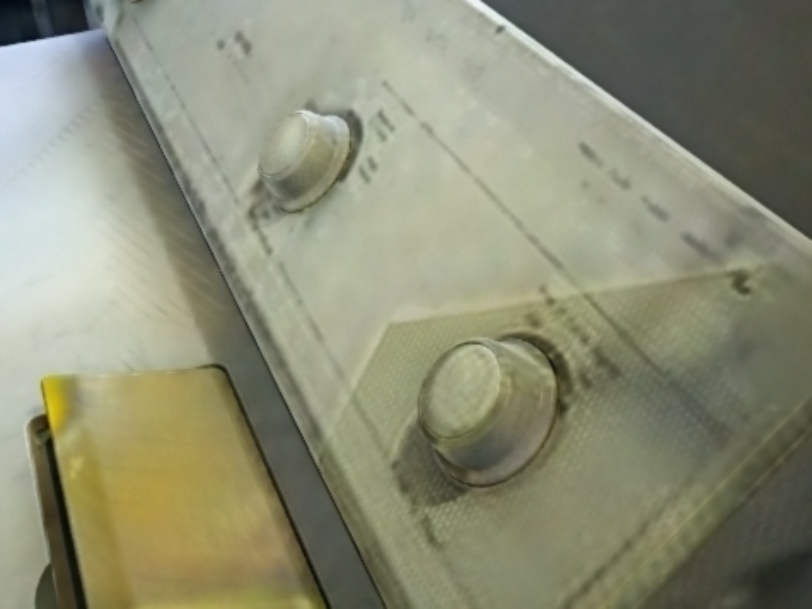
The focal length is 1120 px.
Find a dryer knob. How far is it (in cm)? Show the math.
Location: (311, 166)
Opposite edges: (270, 189), (341, 118)
Span in the image = √((341 - 270)² + (189 - 118)²) = 100 px
True span ≈ 4.6 cm
Distance from the camera = focal length · true span / span in the image = 1120 · 4.6 / 100 = 51.5 cm
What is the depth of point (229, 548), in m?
0.43
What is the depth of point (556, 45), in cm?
103.0
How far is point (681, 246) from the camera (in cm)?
34.3
